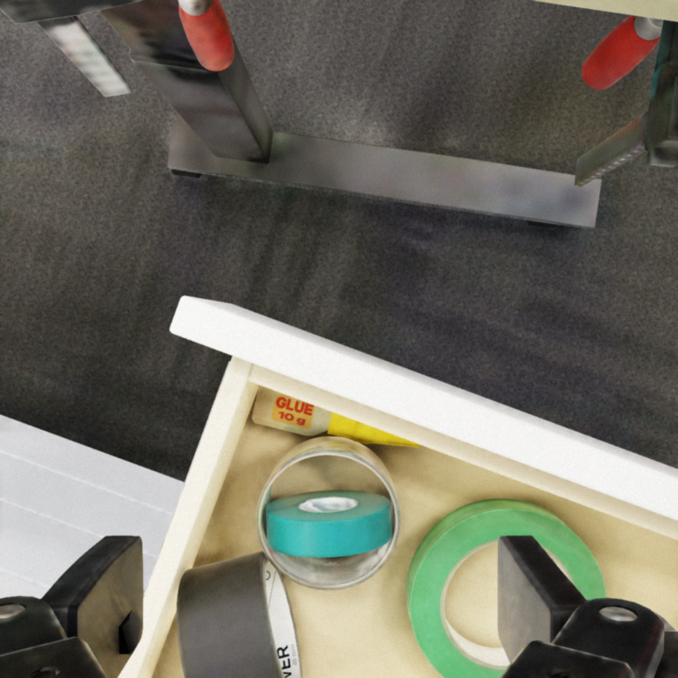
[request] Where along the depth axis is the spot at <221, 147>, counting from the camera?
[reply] 100.5 cm or so.
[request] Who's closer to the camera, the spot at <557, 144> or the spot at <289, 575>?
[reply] Should be the spot at <289, 575>.
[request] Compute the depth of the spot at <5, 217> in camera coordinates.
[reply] Approximately 117.6 cm.
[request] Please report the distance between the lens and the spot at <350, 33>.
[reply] 115.9 cm.
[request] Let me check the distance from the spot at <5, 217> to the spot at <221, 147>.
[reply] Close to 42.8 cm.
